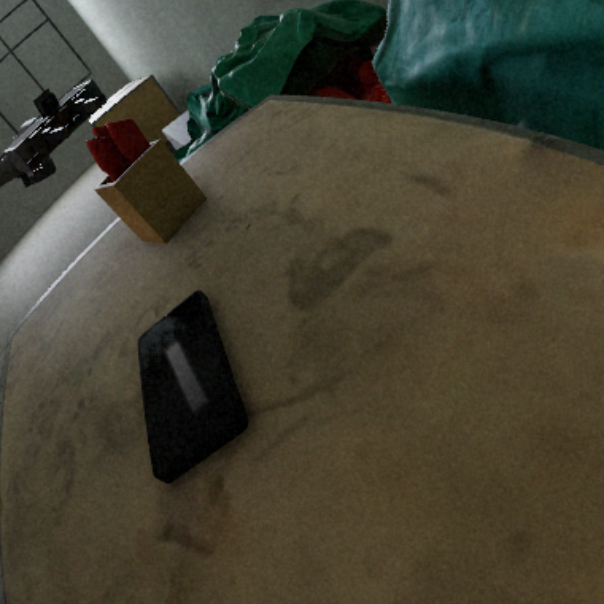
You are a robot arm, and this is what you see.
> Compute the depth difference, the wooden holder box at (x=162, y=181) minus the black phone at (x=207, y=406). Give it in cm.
21.4 centimetres behind.
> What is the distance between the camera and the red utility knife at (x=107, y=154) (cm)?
Roughly 45.1 centimetres from the viewpoint.
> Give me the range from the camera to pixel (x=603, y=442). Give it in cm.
Roughly 15.5 centimetres from the viewpoint.
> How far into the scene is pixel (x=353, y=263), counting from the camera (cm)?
31.7 centimetres from the camera.
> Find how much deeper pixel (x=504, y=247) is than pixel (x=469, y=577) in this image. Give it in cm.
Something like 10.9 centimetres.
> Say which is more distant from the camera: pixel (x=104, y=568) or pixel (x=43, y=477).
Pixel (x=43, y=477), by depth.
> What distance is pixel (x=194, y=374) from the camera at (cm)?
It's roughly 31.0 centimetres from the lens.
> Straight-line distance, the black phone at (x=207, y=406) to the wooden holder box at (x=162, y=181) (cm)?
I get 31.8 centimetres.
